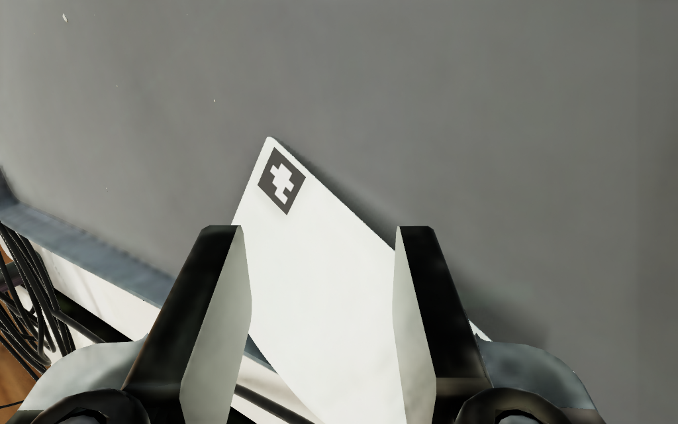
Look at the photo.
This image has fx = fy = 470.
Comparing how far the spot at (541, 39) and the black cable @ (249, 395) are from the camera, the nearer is the spot at (541, 39).
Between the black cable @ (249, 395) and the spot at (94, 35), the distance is 21.6 cm.
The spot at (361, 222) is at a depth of 16.9 cm.
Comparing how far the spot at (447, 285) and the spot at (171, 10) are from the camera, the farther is the spot at (171, 10).
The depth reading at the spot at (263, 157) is 19.3 cm.
